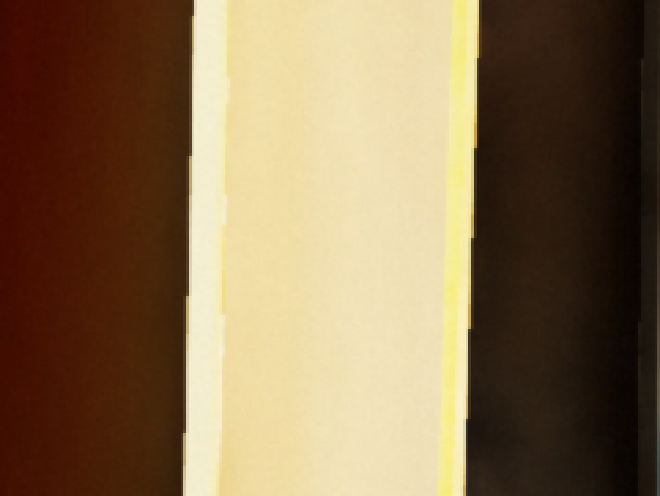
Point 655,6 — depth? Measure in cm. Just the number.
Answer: 30.6
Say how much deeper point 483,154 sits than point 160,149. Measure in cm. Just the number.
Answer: 12.2
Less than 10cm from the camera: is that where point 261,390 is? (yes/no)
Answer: yes
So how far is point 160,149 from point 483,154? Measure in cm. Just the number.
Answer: 12.7
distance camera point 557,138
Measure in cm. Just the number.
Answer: 31.2
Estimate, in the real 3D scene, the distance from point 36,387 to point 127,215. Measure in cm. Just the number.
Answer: 1.8
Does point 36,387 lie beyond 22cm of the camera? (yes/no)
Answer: no
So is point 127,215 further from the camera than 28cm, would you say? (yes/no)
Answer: no
